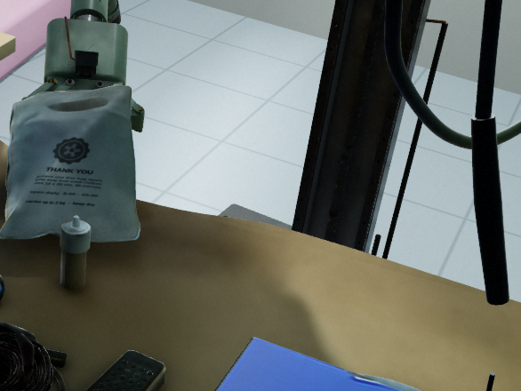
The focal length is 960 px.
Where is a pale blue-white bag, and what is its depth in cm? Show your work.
Pixel: (62, 163)
Opposite edges: (7, 163), (134, 163)
Size in pixels = 134 - 7 = 127 px
Real size ≈ 13.6 cm
Depth = focal length · real size / size in pixels = 960 · 13.6 / 127 = 102.8 cm
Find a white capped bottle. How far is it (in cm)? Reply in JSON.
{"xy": [70, 240], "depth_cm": 94.7}
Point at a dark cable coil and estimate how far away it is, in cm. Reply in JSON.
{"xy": [34, 387], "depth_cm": 79.7}
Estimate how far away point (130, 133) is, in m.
1.061
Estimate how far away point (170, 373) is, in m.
0.901
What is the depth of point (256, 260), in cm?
108.7
